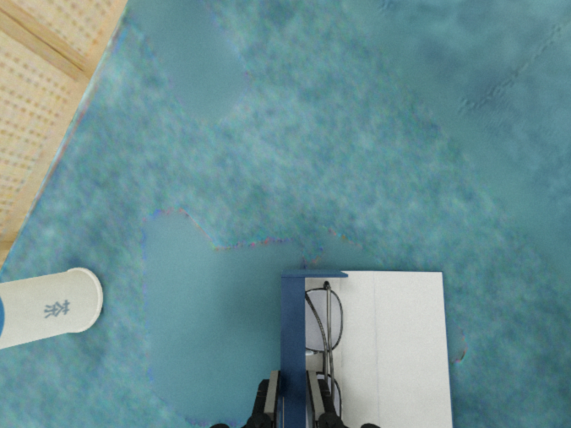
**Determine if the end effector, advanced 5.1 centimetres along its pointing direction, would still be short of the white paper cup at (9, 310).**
No.

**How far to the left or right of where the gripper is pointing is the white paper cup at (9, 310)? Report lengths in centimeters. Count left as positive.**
23.6

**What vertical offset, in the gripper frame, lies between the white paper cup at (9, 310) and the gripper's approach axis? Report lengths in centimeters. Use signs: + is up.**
4.4

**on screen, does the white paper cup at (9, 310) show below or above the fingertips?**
Above.

